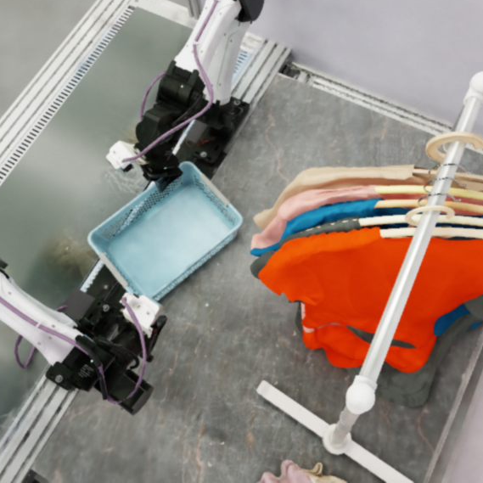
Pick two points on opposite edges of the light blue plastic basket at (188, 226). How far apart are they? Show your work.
Physical size ≈ 30.2 cm
Edge pixels: (113, 275), (218, 189)
Size in pixels = √((218 − 113)² + (275 − 189)²) = 136 px
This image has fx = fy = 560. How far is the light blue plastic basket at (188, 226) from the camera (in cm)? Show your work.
Distance from the camera = focal length × physical size / size in pixels = 560 × 30.2 / 136 = 124.4 cm
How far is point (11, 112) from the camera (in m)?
1.539
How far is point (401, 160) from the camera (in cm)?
140.6
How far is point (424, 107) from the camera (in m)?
1.488
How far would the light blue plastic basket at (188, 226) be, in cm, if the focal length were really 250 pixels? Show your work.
Distance from the camera = focal length × physical size / size in pixels = 250 × 30.2 / 136 = 55.5 cm
